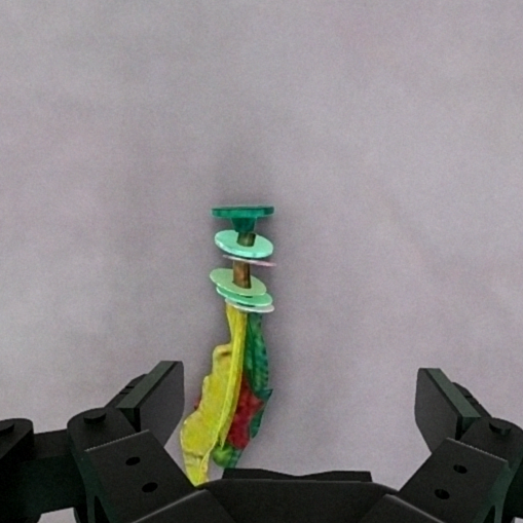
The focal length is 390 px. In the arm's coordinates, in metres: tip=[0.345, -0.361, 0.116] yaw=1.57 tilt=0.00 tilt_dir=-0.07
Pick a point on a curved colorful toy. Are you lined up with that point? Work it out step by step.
Curved colorful toy: at (212, 420)
Going straight down, the gripper lands at: (303, 306)
Gap right in the picture: about -0.057 m
Gap up in the picture: about -0.072 m
Picture right, in the arm's axes = (cos(yaw), sin(yaw)) = (cos(1.57), sin(1.57)) = (0.001, 1.000)
Picture up, in the arm's axes = (-sin(yaw), cos(yaw)) = (-1.000, 0.001)
Move = gap right * picture right + gap up * picture up = -0.057 * (0.001, 1.000) + (-0.072) * (-1.000, 0.001) = (0.072, -0.057) m
Goal = tip + move = (0.345, -0.361) + (0.072, -0.057) = (0.417, -0.418) m
Length of the move = sqrt(0.072^2 + (-0.057)^2) = 0.092 m
Lined up (within 0.02 m)? 0.092 >= 0.02, so no
